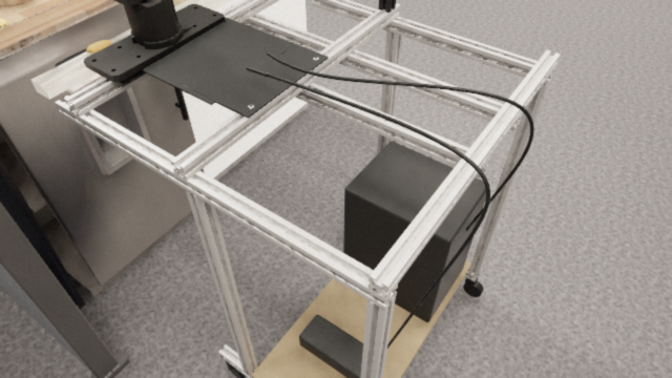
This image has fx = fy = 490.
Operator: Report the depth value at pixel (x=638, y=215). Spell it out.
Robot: One hundred twenty-seven centimetres.
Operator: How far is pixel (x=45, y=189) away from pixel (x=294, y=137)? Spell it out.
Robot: Seventy-four centimetres.
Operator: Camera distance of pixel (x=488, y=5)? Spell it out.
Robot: Two hundred seven centimetres.
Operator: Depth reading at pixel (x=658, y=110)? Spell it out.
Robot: One hundred fifty-eight centimetres.
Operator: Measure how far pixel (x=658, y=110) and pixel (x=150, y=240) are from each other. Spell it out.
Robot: One hundred fifty-seven centimetres.
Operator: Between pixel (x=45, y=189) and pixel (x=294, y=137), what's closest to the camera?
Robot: Pixel (x=45, y=189).
